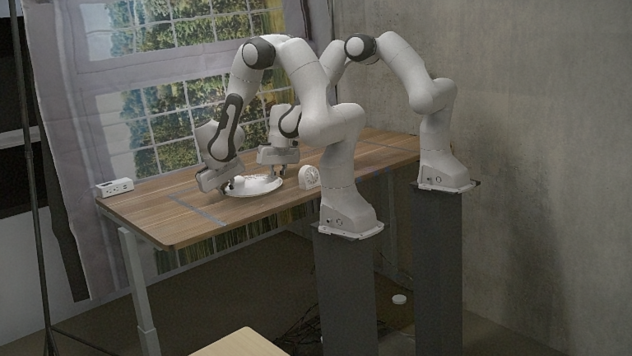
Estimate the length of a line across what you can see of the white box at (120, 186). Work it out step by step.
True size ≈ 14.9 cm
Opposite edges: (97, 192), (133, 183)
Apparent size = √((133 - 97)² + (192 - 183)²) = 37 px
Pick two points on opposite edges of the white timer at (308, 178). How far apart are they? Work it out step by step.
True size ≈ 9.4 cm
Opposite edges: (307, 164), (310, 188)
Apparent size = √((310 - 307)² + (188 - 164)²) = 24 px
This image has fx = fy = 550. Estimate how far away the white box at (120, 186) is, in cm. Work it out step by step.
Distance = focal length · true size / apparent size = 550 · 14.9 / 37 = 221.5 cm
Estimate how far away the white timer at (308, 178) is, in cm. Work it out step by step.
Distance = focal length · true size / apparent size = 550 · 9.4 / 24 = 215.4 cm
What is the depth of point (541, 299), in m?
2.476
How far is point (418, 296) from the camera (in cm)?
227.7
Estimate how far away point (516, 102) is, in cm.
234.2
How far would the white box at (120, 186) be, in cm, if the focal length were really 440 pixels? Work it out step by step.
Distance = focal length · true size / apparent size = 440 · 14.9 / 37 = 177.2 cm
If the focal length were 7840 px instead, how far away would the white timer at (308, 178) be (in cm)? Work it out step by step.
Distance = focal length · true size / apparent size = 7840 · 9.4 / 24 = 3070.7 cm
